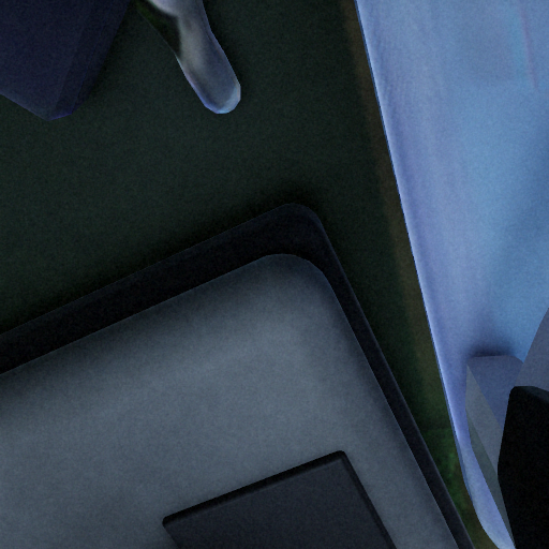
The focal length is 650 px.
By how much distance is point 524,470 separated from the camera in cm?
7.6

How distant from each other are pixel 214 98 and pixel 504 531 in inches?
14.76

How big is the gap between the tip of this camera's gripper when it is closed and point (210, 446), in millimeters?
397

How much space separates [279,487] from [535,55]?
34.6 centimetres

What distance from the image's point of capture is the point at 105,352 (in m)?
0.459

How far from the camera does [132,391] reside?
0.448m

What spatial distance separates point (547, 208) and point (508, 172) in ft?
0.073

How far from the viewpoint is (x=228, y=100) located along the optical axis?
0.528m

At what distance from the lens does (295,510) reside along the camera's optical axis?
1.573 feet

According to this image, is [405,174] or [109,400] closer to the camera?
[405,174]

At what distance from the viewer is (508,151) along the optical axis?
241mm

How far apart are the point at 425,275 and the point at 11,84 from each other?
1.183 ft

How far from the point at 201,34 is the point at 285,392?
280mm

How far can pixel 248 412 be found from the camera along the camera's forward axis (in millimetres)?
453

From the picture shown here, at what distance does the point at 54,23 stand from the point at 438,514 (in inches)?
18.86

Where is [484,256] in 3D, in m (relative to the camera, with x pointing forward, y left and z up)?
(0.257, -0.083, 0.007)

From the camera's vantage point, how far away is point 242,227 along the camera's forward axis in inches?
20.74

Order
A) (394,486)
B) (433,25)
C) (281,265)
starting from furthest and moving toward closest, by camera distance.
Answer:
(394,486) > (281,265) > (433,25)

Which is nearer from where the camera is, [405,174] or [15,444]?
[405,174]

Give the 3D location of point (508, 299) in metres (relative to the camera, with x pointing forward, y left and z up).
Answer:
(0.264, -0.095, -0.010)

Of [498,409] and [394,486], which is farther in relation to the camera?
[394,486]

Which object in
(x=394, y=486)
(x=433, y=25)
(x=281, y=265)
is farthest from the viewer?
(x=394, y=486)

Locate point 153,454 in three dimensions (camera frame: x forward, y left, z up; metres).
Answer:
(0.467, 0.087, -0.129)

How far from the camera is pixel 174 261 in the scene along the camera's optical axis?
1.748 ft

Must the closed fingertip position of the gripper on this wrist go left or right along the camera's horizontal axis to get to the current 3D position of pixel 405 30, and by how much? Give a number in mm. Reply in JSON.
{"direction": "right", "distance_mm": 49}

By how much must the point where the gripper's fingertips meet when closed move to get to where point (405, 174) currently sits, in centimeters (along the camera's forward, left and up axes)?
(16.6, -5.4, 5.8)

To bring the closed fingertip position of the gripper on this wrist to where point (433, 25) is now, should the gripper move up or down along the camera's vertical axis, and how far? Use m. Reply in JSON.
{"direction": "up", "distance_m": 0.105}
